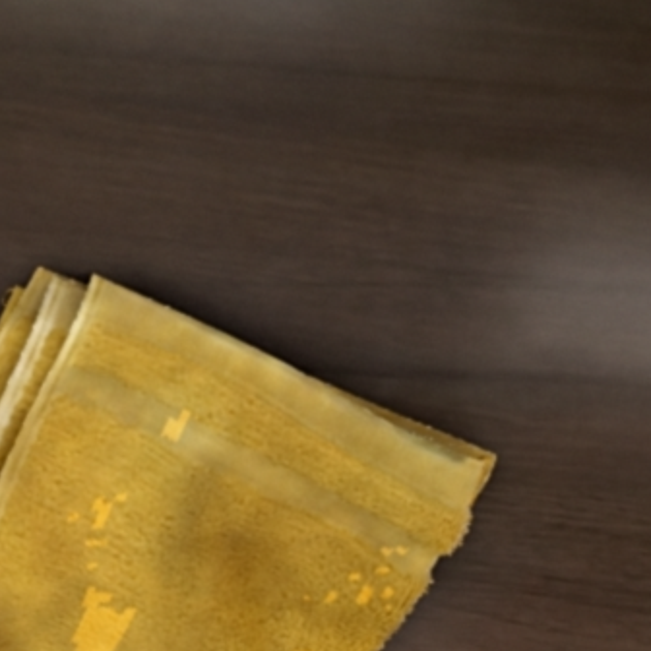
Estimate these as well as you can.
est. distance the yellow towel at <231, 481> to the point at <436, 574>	9.4 centimetres
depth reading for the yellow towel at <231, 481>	14.7 centimetres
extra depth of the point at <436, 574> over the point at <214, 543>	3.6 centimetres
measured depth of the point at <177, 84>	17.0 centimetres
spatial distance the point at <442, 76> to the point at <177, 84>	8.9 centimetres
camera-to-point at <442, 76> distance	19.6 centimetres
